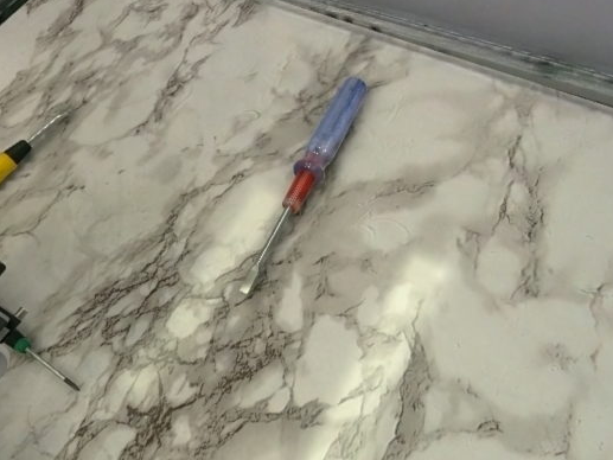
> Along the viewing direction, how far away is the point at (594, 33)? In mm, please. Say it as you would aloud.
four hundred thirty-seven millimetres
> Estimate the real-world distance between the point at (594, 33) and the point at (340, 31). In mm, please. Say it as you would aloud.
two hundred millimetres
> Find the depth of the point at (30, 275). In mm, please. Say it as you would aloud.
three hundred fifty-five millimetres
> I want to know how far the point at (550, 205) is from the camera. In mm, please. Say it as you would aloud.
three hundred seventy millimetres
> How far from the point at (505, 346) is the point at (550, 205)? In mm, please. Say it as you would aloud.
one hundred seven millimetres
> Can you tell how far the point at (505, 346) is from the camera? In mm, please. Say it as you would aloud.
three hundred twenty-five millimetres
